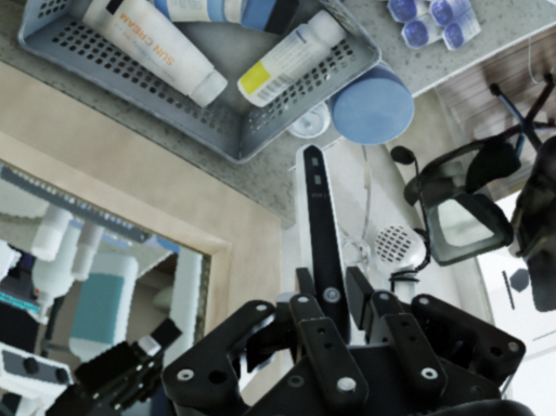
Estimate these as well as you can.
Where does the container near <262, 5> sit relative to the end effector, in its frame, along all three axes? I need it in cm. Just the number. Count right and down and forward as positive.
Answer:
(-3.8, -17.8, 3.7)
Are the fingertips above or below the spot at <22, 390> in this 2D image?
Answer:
Above.
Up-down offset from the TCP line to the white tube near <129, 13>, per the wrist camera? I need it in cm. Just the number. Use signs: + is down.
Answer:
-19.3
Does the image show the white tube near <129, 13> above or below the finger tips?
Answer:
Above.
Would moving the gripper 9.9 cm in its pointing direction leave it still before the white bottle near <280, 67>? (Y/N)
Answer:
N.
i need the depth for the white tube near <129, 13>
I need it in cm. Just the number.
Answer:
15.8
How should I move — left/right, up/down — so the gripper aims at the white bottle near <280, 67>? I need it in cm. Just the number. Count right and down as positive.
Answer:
(-2.5, -14.2)
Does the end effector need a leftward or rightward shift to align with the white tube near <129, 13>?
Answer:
left
